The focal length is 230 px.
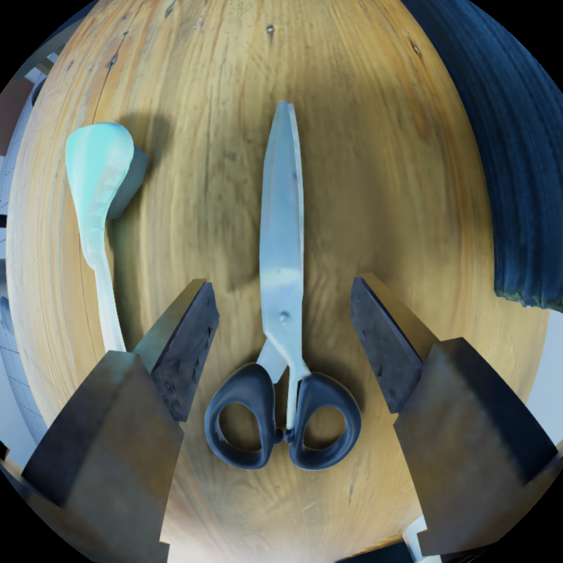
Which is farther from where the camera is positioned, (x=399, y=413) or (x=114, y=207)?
(x=114, y=207)

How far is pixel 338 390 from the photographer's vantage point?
0.08 m

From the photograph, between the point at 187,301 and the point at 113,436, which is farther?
the point at 187,301

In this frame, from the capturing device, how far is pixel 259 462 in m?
0.09

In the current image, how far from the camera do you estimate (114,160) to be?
0.06 metres

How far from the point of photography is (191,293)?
0.197 feet

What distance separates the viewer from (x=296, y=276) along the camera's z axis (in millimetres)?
80

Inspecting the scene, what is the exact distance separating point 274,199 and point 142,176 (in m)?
0.06

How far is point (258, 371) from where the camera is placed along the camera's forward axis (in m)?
0.08

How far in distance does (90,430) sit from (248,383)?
6.7 cm

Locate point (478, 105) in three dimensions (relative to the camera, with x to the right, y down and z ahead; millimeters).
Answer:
(108, -97, 68)

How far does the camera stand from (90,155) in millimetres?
59

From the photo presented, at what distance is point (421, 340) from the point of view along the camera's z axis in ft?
0.13

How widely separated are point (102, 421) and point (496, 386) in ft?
0.17

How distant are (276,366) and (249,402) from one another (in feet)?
0.06

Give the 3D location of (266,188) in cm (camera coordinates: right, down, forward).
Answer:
(-0.5, -3.3, 7.7)

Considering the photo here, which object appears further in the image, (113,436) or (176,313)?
(176,313)
